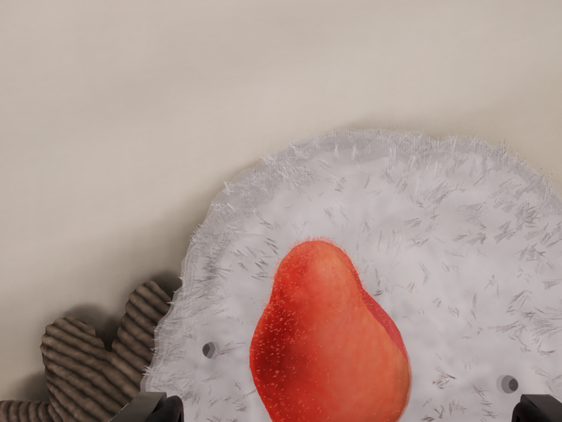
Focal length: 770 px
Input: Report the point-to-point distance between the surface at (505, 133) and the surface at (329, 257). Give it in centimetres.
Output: approximately 11.0 centimeters
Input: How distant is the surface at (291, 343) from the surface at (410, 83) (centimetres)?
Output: approximately 10.5 centimeters
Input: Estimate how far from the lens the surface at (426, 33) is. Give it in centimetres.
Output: approximately 19.5 centimeters
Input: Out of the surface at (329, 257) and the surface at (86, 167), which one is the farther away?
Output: the surface at (86, 167)
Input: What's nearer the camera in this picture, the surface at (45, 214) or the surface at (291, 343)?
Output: the surface at (291, 343)
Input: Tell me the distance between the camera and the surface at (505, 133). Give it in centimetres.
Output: approximately 20.1 centimeters
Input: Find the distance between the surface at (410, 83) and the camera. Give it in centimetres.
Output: approximately 19.8 centimeters
